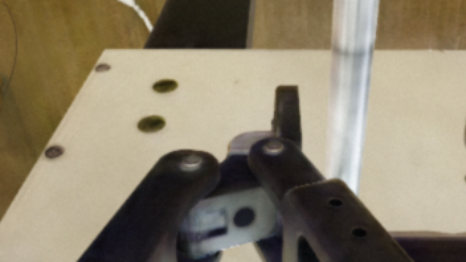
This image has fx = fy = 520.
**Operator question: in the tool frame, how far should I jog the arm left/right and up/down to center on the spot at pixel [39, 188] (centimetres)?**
It's 19.2 centimetres left and 12.1 centimetres down in the gripper's frame.

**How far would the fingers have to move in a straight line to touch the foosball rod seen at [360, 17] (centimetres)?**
3.1 centimetres away.

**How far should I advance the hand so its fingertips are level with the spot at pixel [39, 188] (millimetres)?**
It's 131 millimetres.

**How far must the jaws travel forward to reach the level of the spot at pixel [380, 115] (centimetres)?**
20.5 centimetres in the pointing direction.

